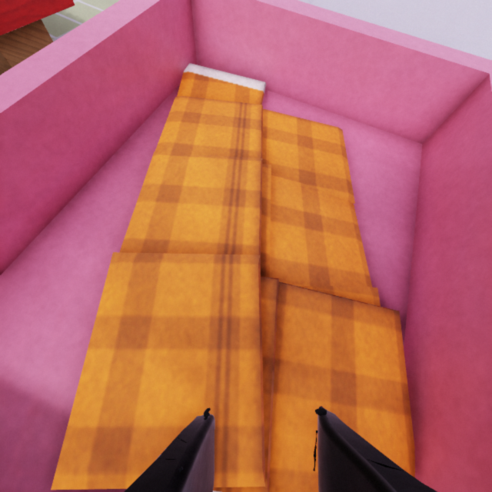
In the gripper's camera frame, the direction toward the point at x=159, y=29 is up.
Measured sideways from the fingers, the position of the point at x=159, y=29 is seven centimetres to the left.
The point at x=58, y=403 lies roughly eleven centimetres from the fingertips.
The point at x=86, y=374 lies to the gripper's left.
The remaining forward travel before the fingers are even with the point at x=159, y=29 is nine centimetres.
